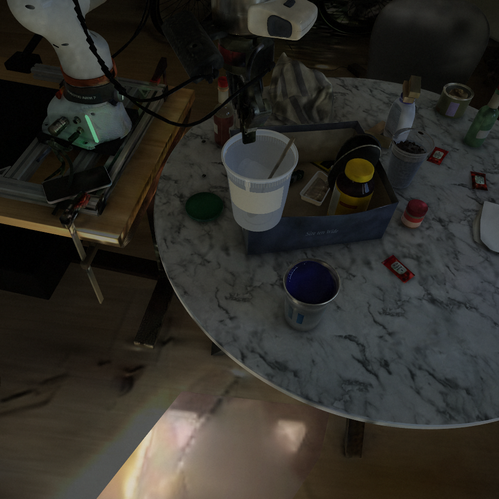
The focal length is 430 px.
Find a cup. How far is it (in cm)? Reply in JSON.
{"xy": [298, 316], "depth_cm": 75.2}
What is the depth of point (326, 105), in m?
1.14
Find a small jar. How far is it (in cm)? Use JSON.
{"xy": [413, 219], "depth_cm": 93.9}
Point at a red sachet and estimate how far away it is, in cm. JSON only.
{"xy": [397, 268], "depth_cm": 89.0}
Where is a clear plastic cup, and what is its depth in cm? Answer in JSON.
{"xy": [404, 166], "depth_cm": 98.0}
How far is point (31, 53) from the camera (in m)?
1.35
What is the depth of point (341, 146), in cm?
96.0
